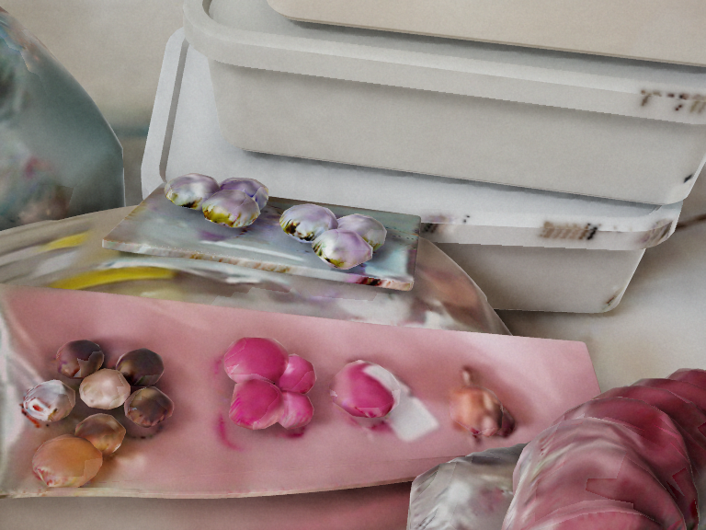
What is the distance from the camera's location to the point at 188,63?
1.474 feet

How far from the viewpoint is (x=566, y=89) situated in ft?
1.175

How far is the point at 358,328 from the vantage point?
329mm

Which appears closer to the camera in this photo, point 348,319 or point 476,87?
point 348,319

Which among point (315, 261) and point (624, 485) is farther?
point (315, 261)

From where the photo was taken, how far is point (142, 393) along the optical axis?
28.1cm

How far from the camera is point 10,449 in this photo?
0.265 meters

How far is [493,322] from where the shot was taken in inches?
14.29

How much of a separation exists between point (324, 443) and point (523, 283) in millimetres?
142

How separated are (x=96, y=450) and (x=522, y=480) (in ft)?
0.309

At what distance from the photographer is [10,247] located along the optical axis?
0.364 metres

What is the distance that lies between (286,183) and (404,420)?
0.117 meters

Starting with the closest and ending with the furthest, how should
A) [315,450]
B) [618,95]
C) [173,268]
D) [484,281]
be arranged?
[315,450], [173,268], [618,95], [484,281]

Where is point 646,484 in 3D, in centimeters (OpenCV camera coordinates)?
(5.6, 4.2, 23.0)

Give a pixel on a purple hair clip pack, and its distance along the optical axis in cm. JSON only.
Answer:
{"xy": [205, 227], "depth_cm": 34.7}

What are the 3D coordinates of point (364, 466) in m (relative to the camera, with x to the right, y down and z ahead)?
(0.003, 0.049, 0.297)

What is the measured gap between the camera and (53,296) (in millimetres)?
296

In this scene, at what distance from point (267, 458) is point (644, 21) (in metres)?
0.171
